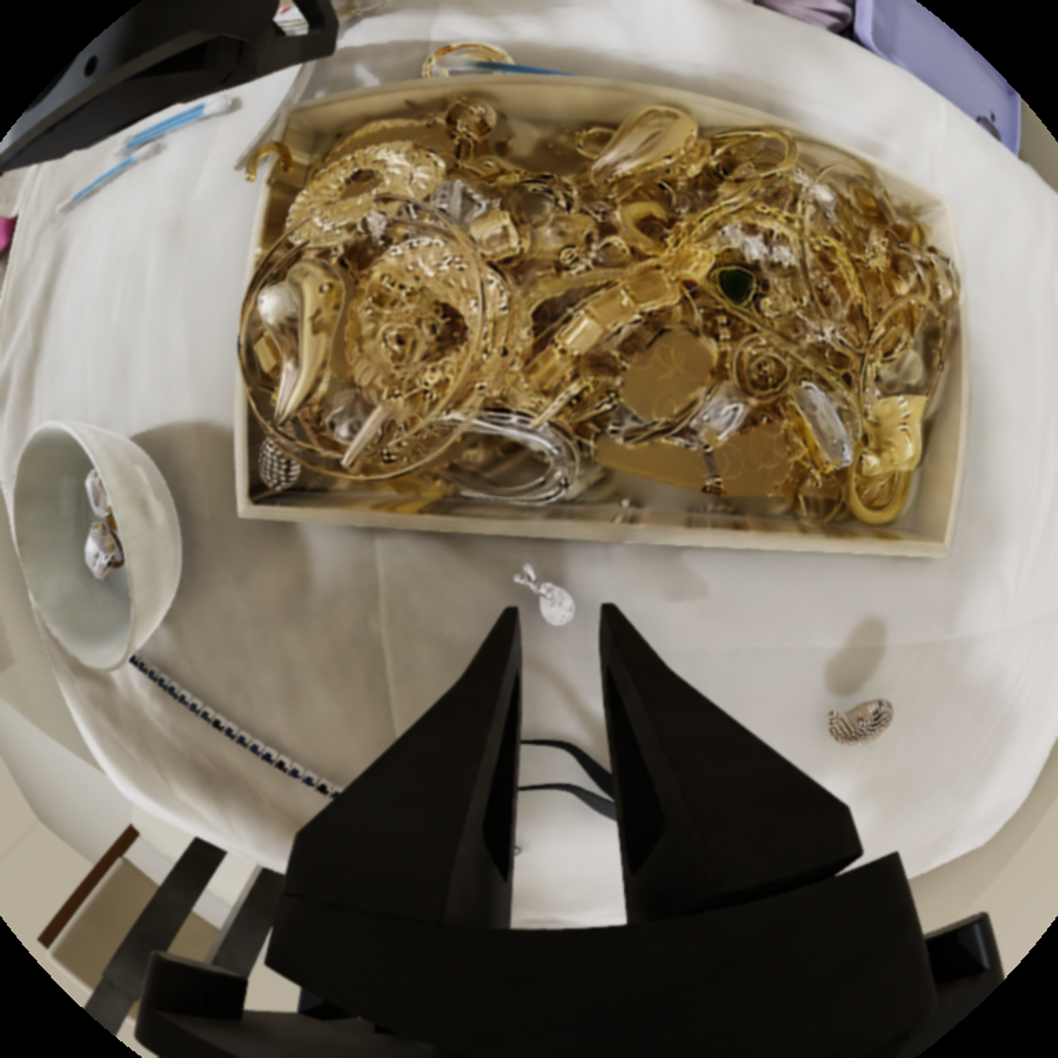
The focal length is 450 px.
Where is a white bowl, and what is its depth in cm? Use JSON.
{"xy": [69, 609], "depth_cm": 10.9}
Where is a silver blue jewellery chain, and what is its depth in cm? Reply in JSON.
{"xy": [229, 728], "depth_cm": 14.0}
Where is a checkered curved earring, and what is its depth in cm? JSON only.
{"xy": [865, 729], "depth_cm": 11.7}
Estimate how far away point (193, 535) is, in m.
0.126
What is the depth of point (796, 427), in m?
0.096
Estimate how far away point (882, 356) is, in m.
0.098
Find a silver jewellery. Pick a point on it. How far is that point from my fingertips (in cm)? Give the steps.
Where the fingertips would meet: at (560, 623), depth ≈ 11.0 cm
Silver jewellery: at (559, 605), depth ≈ 11.7 cm
Forward = object depth - fingertip depth = 11.7 - 11.0 = 0.7 cm
Right of the fingertips ≈ 0.0 cm
Down from the fingertips ≈ -0.3 cm
Straight-line distance = √(forward² + right² + down²) = √(0.7² + 0.0² + (-0.3)²) = 0.8 cm
